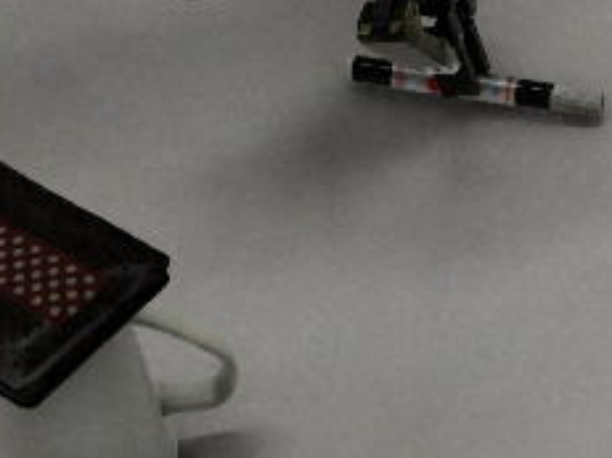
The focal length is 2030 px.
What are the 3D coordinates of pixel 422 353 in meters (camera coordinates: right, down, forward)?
(0.057, 0.061, 0.994)

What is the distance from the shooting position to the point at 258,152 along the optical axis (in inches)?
43.70

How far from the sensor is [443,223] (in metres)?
1.055

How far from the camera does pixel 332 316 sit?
101.9cm

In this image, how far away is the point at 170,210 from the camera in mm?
1086

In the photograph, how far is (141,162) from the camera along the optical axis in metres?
1.115

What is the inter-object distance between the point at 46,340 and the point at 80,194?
28.2 centimetres

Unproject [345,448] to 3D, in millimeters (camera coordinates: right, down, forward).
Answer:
(18, 104, 958)

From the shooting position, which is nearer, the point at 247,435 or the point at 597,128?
the point at 247,435

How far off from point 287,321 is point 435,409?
0.097 meters

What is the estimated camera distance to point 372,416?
0.970 meters

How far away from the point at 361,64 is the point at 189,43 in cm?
11.2

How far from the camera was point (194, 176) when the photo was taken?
1.103m

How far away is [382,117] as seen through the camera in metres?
1.117

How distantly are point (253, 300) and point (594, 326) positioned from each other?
17.4 cm

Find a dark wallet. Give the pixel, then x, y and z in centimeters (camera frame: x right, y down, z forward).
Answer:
(41, 303), at (-10.7, 3.0, 83.9)
